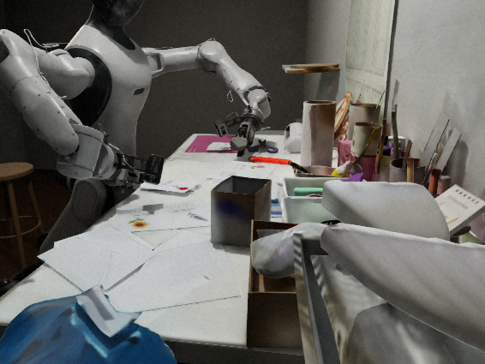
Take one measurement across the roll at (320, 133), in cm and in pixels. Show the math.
Physical span ≈ 9.1 cm
Edges: (301, 132), (334, 134)
Span in the image = sqrt((334 - 301)^2 + (134 - 132)^2) = 33 px
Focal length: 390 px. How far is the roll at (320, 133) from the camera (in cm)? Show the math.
Distance = focal length * physical span / span in the image = 390 * 9.1 / 33 = 107.5 cm
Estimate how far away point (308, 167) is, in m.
1.06
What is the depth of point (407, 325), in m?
0.22
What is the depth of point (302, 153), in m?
1.15
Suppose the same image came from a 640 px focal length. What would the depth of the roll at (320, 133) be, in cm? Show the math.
Distance = focal length * physical span / span in the image = 640 * 9.1 / 33 = 176.5 cm
